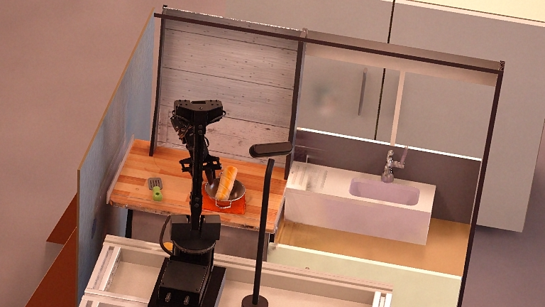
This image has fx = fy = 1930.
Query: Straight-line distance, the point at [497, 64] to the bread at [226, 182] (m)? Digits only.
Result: 0.68
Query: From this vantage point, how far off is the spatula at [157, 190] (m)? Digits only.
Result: 4.49
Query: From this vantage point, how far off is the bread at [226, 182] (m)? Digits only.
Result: 4.49
